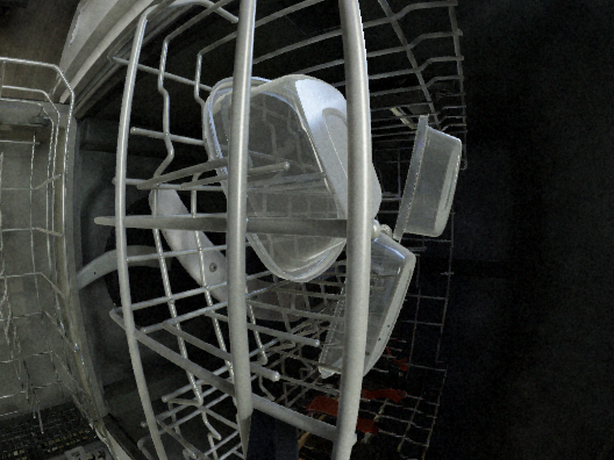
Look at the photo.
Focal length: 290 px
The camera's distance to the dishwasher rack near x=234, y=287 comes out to 64 mm.
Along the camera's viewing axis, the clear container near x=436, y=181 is 307 mm out.
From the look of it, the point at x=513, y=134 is 425 mm from the camera.
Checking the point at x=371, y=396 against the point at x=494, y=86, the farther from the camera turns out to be the point at x=371, y=396.
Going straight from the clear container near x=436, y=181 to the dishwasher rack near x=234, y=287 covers 302 mm.
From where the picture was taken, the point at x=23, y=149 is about 287 mm away.
